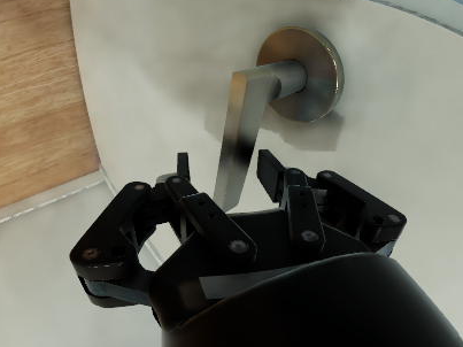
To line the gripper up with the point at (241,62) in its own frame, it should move 23 millimeters right and 69 millimeters up.
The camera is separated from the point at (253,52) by 184 millimeters.
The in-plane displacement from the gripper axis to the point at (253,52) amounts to 29 millimeters right and 78 millimeters up.
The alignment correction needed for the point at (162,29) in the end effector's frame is 50 millimeters left and 110 millimeters up.
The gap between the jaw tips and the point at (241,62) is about 88 millimeters.
